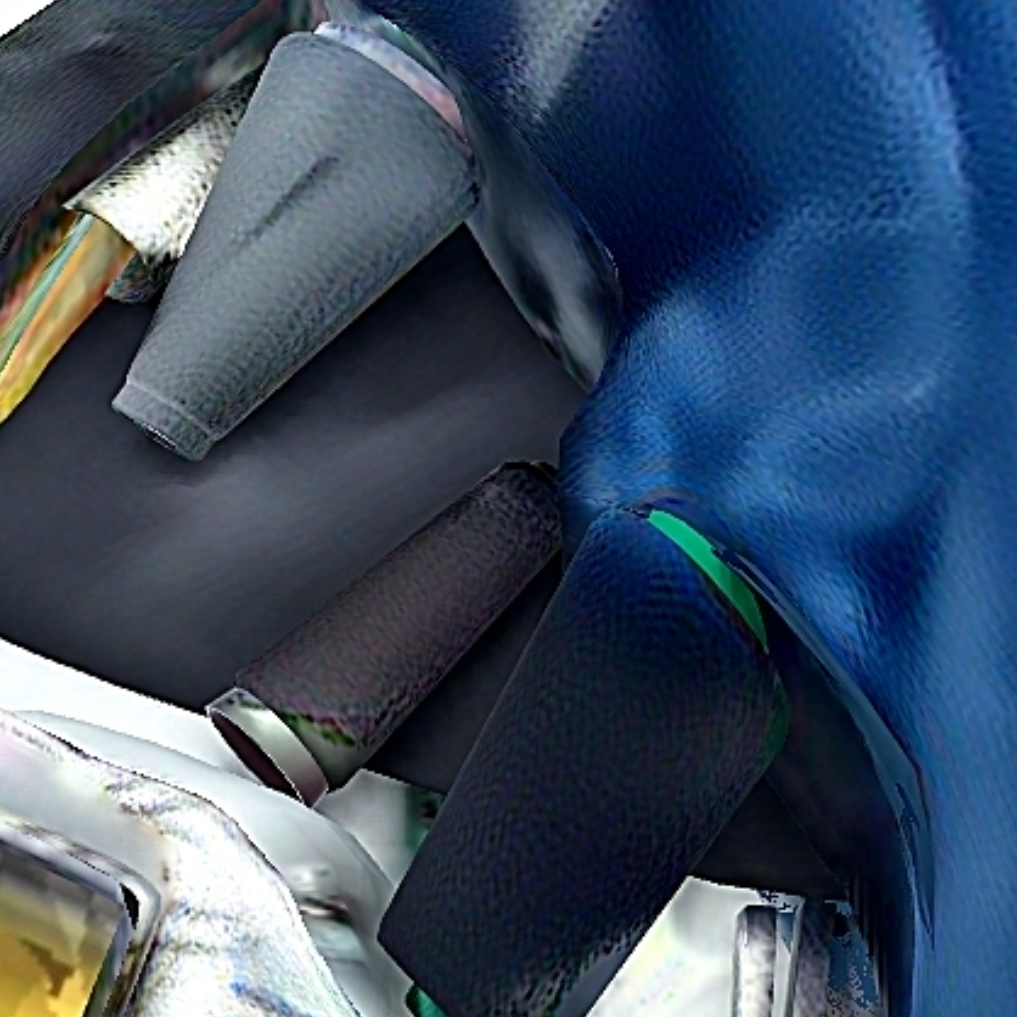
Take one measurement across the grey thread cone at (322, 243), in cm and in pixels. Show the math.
Actual size ≈ 9.8 cm
Edge pixels: (242, 420), (408, 56)
Size in pixels = √((408 − 242)² + (420 − 56)²) = 400 px
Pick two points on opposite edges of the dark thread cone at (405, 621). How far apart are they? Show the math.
Actual size ≈ 2.9 cm
Edge pixels: (360, 576), (452, 668)
Size in pixels = √((452 − 360)² + (668 − 576)²) = 130 px
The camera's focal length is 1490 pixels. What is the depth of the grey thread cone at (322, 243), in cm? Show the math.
Distance = focal length × actual size ÷ size in pixels = 1490 × 9.8 ÷ 400 = 36.5 cm
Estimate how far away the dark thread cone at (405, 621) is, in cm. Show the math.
Distance = focal length × actual size ÷ size in pixels = 1490 × 2.9 ÷ 130 = 33.2 cm
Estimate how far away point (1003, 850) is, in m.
0.26
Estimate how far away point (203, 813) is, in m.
0.27
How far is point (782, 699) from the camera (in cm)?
29.8
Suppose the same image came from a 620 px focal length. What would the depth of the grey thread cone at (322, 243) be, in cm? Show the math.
Distance = focal length × actual size ÷ size in pixels = 620 × 9.8 ÷ 400 = 15.2 cm
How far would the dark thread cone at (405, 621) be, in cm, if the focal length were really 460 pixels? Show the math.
Distance = focal length × actual size ÷ size in pixels = 460 × 2.9 ÷ 130 = 10.3 cm
